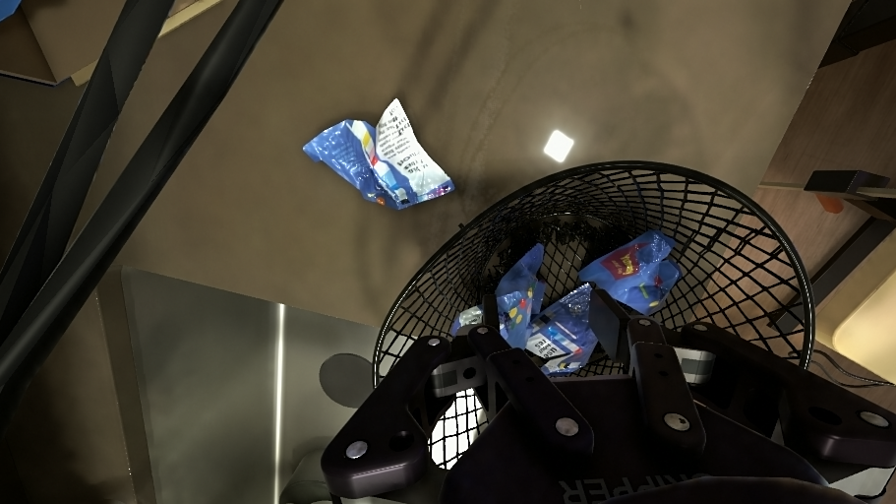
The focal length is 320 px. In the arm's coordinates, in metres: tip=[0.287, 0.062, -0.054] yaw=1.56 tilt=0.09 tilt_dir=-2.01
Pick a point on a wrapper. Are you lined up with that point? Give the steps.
Wrapper: pixel (519, 294)
Going straight down, the gripper lands at: (536, 282)
Gap right in the picture: about -0.012 m
Gap up in the picture: about 0.005 m, ignoring height (the point only appears below the landing spot because of the viewpoint)
Picture right, in the arm's axes = (cos(yaw), sin(yaw)) = (cos(1.56), sin(1.56)) = (0.011, 1.000)
Picture up, in the arm's axes = (-sin(yaw), cos(yaw)) = (-1.000, 0.011)
Move = gap right * picture right + gap up * picture up = -0.012 * (0.011, 1.000) + 0.005 * (-1.000, 0.011) = (-0.005, -0.012) m
Target = tip + move = (0.287, 0.062) + (-0.005, -0.012) = (0.282, 0.050) m
Length of the move = sqrt((-0.005)^2 + (-0.012)^2) = 0.013 m
Lined up (within 0.02 m)? 0.013 < 0.02, so yes
